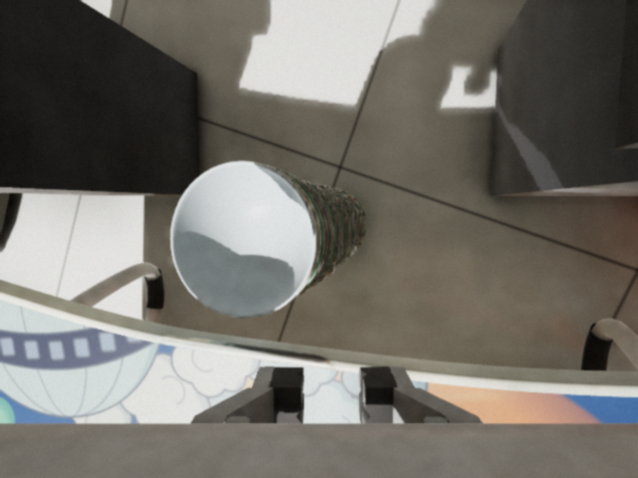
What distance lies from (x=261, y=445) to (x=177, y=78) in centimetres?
41.2

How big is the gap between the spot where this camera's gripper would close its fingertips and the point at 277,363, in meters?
0.034

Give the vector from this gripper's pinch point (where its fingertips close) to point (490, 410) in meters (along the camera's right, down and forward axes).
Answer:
(0.059, 0.013, 0.009)

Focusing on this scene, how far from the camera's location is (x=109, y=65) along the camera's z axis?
1.002 feet

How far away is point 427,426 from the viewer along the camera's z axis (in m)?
0.075

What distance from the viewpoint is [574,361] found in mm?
371

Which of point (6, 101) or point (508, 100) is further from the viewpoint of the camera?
point (508, 100)

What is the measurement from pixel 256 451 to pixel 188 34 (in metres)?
0.477

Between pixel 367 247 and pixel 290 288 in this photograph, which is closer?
pixel 290 288

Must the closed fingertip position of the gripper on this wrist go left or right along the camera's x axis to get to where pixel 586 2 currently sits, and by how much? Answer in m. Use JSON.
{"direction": "right", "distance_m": 0.124}

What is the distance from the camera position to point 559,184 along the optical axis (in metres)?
0.205

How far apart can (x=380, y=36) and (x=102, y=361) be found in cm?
37.6

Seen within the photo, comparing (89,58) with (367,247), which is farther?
(367,247)

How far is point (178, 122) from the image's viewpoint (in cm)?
40.0

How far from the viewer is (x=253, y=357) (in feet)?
0.515

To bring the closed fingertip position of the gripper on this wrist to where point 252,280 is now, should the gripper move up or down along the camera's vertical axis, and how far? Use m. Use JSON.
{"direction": "up", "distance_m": 0.028}

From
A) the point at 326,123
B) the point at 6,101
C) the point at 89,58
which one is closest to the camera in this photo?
the point at 6,101

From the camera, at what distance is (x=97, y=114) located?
29.5 centimetres

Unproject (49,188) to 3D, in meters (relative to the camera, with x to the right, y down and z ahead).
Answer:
(-0.185, -0.034, 0.257)

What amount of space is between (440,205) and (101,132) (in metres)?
0.315

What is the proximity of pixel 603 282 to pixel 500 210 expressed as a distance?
116mm

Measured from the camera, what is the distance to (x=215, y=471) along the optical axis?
6.2 cm

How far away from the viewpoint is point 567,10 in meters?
0.201

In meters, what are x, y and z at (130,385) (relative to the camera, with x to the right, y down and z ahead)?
(-0.087, 0.068, 0.173)

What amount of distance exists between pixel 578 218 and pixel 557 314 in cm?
9.5

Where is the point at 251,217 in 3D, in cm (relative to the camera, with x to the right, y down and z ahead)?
(-3.7, -1.2, 20.8)

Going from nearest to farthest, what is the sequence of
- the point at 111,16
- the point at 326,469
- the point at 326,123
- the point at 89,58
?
the point at 326,469 < the point at 89,58 < the point at 326,123 < the point at 111,16
